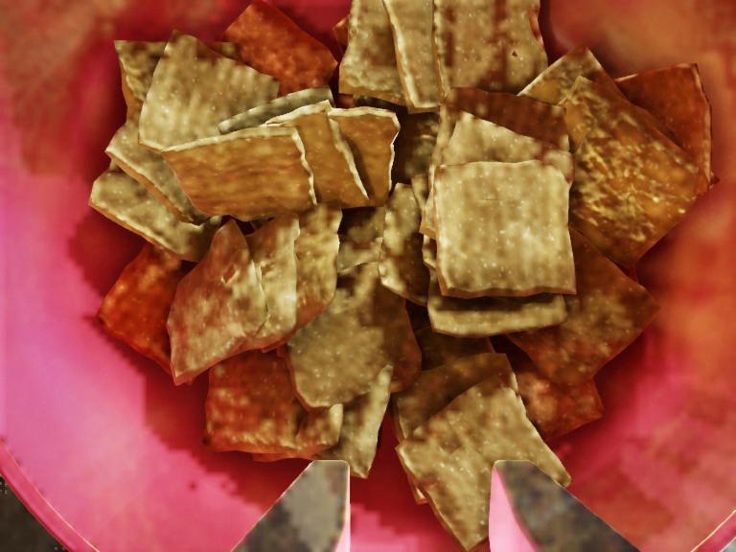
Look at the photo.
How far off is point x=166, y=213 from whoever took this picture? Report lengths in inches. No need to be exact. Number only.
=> 5
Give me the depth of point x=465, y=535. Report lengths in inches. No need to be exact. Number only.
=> 5
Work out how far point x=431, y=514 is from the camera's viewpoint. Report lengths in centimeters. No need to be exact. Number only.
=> 14
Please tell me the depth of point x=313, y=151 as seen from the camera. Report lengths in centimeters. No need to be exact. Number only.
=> 13
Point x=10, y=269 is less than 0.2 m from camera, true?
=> Yes.
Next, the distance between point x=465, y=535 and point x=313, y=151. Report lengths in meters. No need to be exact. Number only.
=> 0.06
